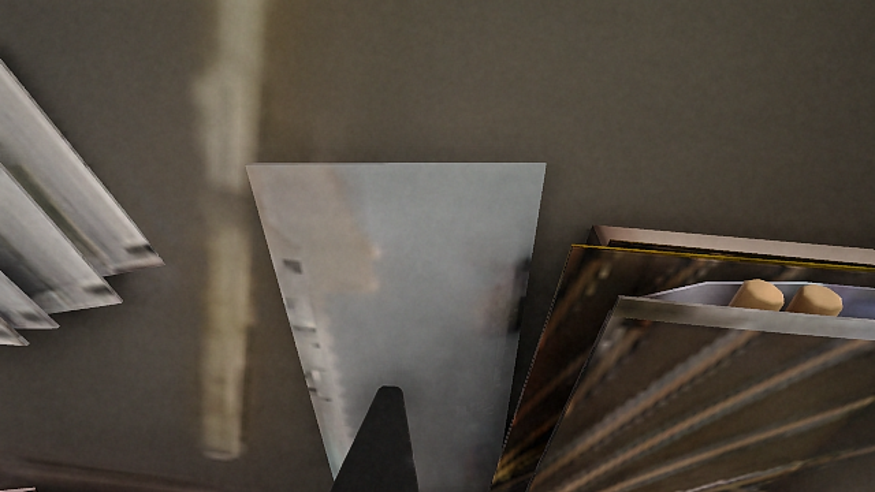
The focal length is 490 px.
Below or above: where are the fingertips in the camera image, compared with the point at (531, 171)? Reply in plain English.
The fingertips appear below the point at (531, 171) in the camera image.

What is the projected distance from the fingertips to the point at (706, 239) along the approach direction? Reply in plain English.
0.5 centimeters along the approach axis.

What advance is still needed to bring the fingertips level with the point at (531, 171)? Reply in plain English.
Roughly 0.5 centimeters ahead of the tips.

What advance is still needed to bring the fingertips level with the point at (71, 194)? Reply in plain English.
0.6 centimeters more.

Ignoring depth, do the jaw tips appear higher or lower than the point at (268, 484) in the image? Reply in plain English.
The jaw tips are higher in the image.

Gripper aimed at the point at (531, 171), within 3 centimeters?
No.

